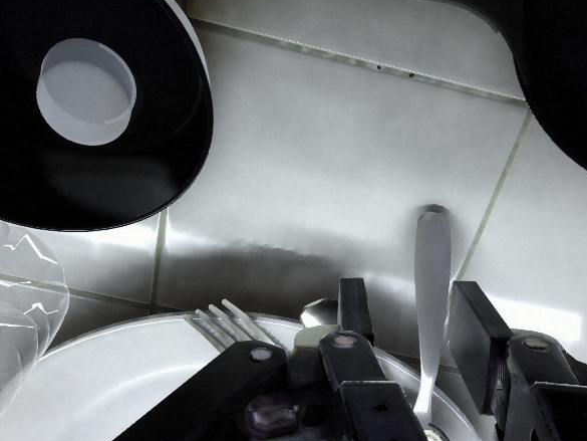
wrist-cam vertical offset from the gripper axis to the spot at (184, 62) - 2.8 in up
claw tip to the metal fork near (265, 338) distance - 2.2 in
fingertips to the spoon near (431, 287) - 1.1 in
